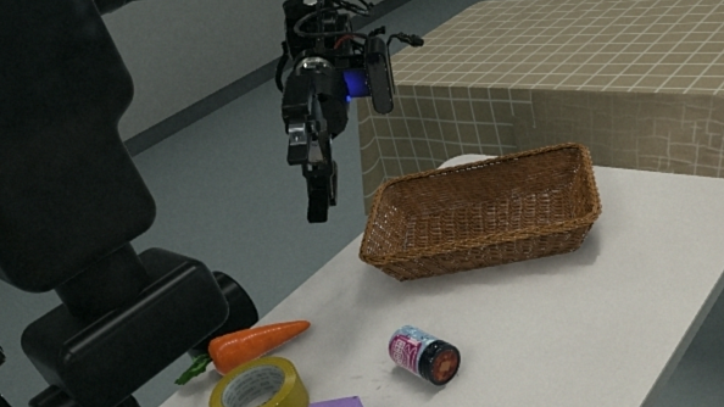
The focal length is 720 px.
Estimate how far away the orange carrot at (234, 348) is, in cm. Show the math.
Actual span ≈ 16.5 cm
Opposite edges: (177, 379), (287, 321)
Apparent span = √((287 - 177)² + (379 - 321)²) = 124 px
Depth = focal length · actual span / apparent span = 720 · 16.5 / 124 = 95.8 cm
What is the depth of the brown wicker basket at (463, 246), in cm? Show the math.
Actual span ≈ 34.9 cm
Opposite edges: (362, 239), (597, 192)
Apparent span = √((597 - 362)² + (239 - 192)²) = 240 px
Depth = focal length · actual span / apparent span = 720 · 34.9 / 240 = 104.7 cm
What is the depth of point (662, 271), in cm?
93.2
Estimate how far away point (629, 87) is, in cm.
141.7
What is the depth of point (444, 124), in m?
1.75
